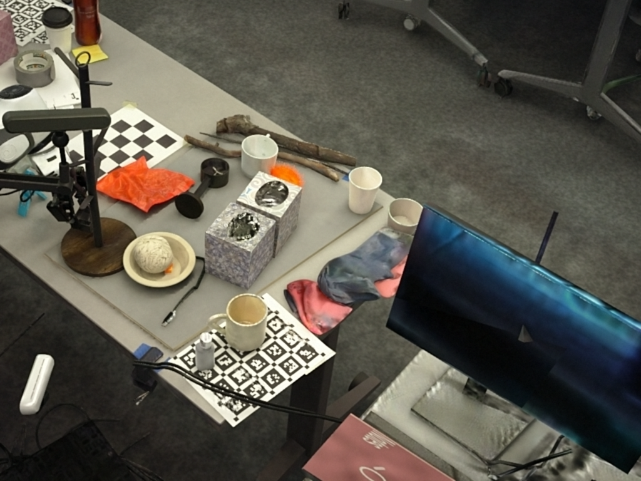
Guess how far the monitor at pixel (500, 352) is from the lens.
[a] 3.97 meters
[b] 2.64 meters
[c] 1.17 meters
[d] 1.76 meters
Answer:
d
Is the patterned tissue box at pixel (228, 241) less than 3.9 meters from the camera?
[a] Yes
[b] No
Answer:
a
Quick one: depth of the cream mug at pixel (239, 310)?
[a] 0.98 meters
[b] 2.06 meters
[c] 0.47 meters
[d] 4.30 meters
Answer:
b
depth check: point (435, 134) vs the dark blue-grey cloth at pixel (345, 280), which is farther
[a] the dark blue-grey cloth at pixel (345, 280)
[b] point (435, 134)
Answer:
b
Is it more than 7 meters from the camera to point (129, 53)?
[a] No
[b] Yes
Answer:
a
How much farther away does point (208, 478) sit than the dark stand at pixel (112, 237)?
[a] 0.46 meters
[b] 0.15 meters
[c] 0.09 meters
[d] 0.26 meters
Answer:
a
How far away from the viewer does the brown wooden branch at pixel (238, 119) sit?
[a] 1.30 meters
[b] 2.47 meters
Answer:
b
